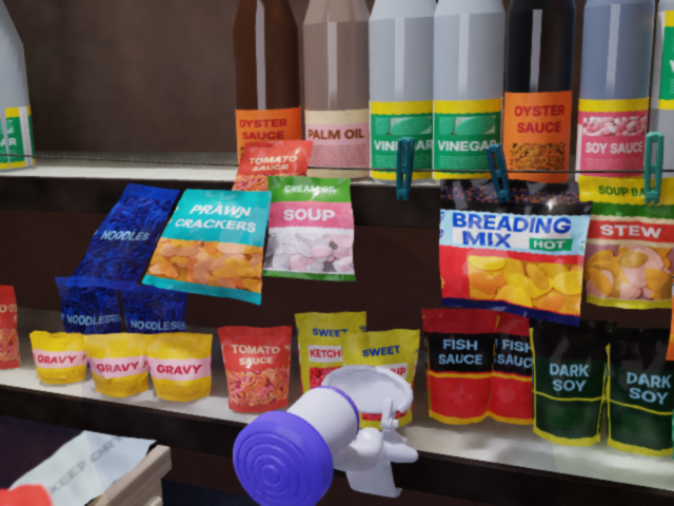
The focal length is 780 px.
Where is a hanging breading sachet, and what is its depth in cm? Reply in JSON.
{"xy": [476, 235], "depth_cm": 75.2}
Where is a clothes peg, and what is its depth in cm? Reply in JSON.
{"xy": [659, 157], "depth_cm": 65.9}
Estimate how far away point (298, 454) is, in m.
0.603
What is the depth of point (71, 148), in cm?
132.4
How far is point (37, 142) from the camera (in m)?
1.350
